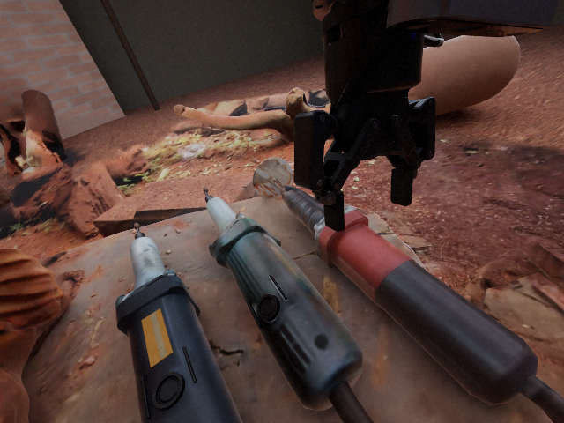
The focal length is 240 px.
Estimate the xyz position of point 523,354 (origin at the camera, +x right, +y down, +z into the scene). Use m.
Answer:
(0.153, 0.091, 0.151)

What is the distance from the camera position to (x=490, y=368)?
0.151 metres

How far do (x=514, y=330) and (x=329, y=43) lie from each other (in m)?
0.507

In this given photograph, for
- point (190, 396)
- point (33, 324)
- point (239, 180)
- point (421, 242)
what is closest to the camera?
point (190, 396)

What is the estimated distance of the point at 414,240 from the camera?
2.026ft

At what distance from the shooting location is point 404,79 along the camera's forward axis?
0.555 feet

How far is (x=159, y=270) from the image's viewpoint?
0.898 feet

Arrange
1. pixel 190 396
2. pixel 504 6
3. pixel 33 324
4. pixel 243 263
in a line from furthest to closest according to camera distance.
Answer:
pixel 33 324, pixel 243 263, pixel 190 396, pixel 504 6

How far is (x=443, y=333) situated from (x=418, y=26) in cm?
19.3

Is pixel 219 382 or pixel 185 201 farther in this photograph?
pixel 185 201

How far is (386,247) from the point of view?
0.762 feet

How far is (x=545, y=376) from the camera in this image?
33.3 centimetres

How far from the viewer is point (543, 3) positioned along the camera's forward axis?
5.06 inches

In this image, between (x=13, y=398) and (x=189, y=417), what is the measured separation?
16.5cm

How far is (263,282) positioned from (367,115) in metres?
0.168

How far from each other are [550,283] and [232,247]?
1.854 feet

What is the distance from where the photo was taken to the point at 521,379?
14.5 centimetres

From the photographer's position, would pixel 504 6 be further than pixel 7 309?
No

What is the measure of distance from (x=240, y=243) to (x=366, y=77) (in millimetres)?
192

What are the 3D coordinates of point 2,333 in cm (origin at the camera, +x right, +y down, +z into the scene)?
(-25.3, 11.0, 21.5)

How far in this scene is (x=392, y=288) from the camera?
205 millimetres

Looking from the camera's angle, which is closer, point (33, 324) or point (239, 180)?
point (33, 324)

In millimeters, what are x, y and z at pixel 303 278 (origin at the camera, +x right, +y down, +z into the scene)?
(20, 63, 221)
